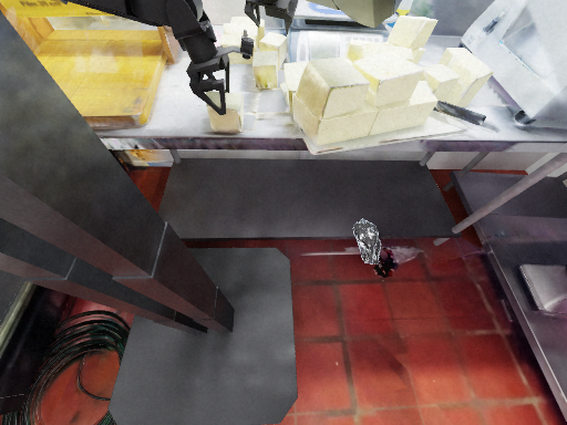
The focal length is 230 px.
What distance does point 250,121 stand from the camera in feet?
1.931

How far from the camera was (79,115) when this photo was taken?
16.4 cm

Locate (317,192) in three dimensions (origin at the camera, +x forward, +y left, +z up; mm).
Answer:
(1339, -199, 121)

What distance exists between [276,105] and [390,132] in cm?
31.1

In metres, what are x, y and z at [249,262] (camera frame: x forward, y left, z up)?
(0.997, 0.148, -0.221)

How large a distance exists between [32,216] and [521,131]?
98.1 cm

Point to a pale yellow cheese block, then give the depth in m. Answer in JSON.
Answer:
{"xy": [222, 124], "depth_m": 0.546}

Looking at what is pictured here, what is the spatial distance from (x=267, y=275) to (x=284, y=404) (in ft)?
1.424

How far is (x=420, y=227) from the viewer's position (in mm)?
1247

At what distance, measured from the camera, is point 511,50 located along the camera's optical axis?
2.267 ft

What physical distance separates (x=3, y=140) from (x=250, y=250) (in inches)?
36.76

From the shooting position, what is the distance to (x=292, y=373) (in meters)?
0.793

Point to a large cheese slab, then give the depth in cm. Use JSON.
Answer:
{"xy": [404, 109], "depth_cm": 53.0}

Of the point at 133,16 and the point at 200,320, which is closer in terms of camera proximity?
the point at 133,16

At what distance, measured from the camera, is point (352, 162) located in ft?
4.877

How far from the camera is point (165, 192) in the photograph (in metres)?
1.279

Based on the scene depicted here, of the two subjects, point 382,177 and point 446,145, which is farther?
point 382,177

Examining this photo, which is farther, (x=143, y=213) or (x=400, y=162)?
(x=400, y=162)

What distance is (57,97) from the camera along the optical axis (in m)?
0.147

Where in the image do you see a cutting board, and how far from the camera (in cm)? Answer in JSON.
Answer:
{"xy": [442, 122], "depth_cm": 61.3}
